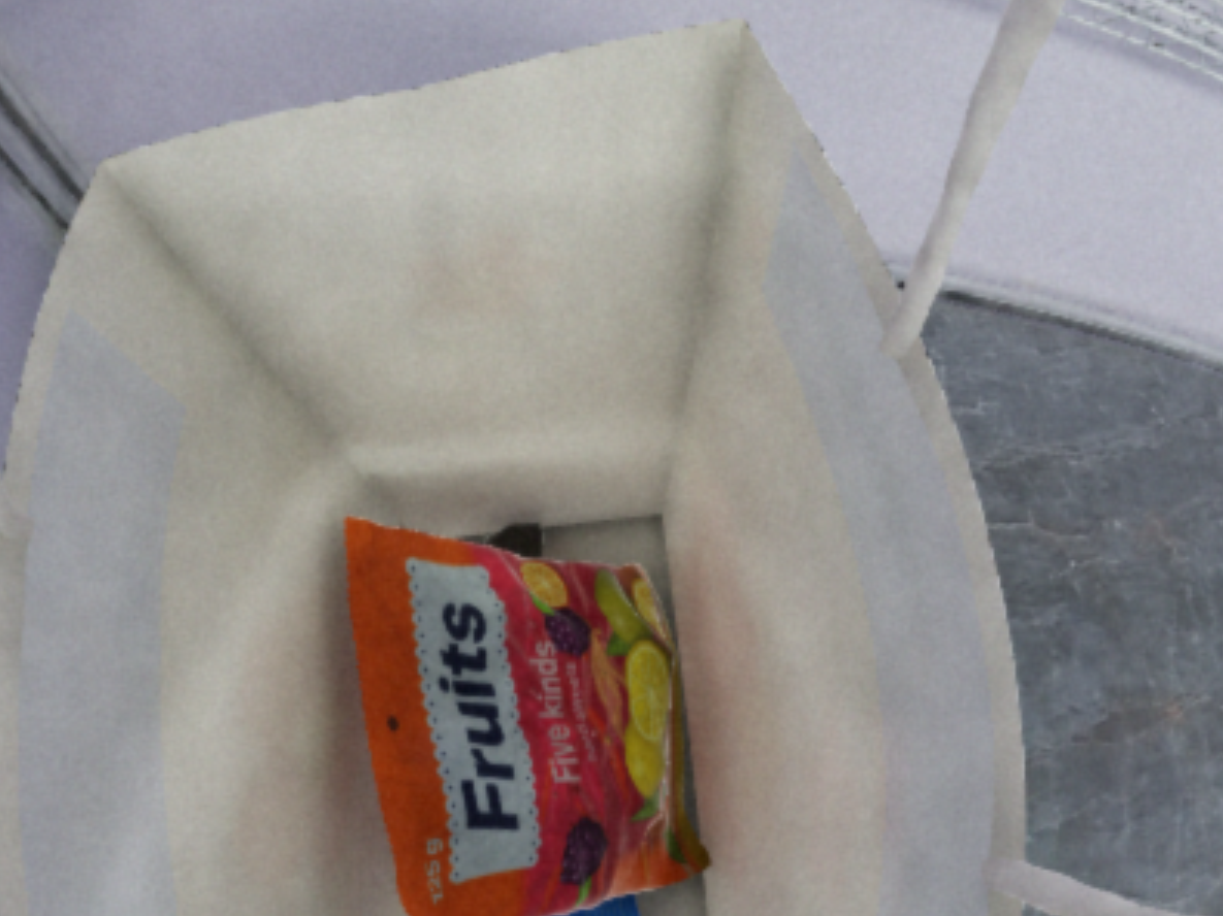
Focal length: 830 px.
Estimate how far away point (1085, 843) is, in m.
0.32
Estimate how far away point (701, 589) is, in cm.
29.2
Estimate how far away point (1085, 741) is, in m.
0.34
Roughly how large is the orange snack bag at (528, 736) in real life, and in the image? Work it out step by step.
True size ≈ 12.5 cm
Endpoints: (497, 547), (558, 915)
Size in the image = sqrt((558 - 497)^2 + (915 - 547)^2) = 373 px
